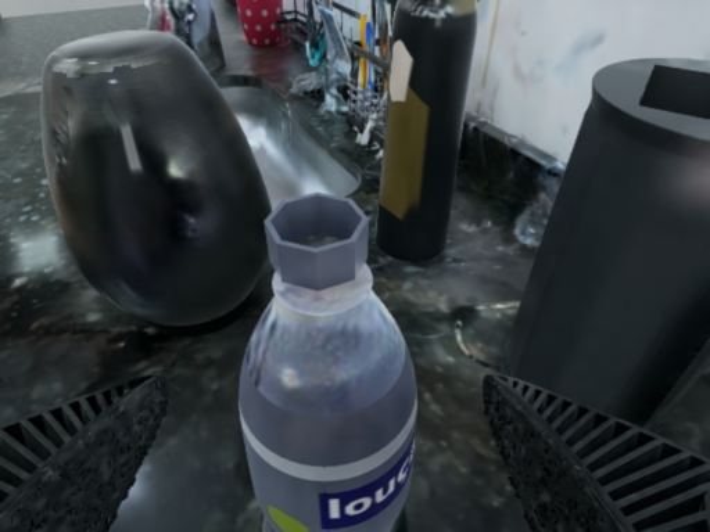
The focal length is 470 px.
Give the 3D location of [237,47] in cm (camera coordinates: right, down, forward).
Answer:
(-23.3, -43.5, 93.1)

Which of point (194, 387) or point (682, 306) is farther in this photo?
point (194, 387)

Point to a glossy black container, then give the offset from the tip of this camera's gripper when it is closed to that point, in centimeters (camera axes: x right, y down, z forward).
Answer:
(122,161), offset (-11.7, -8.3, 11.0)

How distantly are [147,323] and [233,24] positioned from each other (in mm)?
932

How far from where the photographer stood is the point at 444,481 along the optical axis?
0.896ft

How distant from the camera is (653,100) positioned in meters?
0.235

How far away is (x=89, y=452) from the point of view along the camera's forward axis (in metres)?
0.091

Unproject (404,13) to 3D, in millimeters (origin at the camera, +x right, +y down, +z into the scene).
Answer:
(32, -167, 309)

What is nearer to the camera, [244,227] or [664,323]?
[664,323]

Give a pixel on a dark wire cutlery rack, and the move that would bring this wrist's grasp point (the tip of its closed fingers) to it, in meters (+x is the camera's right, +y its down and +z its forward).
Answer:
(350, 114), offset (0.001, -0.229, 0.481)

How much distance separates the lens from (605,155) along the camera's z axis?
19.8 cm

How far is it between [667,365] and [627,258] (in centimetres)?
6.8

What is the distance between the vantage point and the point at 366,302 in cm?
11.0

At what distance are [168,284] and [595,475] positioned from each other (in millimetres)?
262

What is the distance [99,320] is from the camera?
369 mm

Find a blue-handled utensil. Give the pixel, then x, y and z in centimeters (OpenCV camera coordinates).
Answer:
[370, 42], at (1.8, -25.0, 52.3)

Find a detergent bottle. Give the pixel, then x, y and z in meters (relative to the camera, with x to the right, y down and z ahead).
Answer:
(337,410), at (-0.004, 0.035, 0.112)

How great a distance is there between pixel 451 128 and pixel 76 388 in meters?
0.324

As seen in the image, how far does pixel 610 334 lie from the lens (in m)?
0.230

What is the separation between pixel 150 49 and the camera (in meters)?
0.254
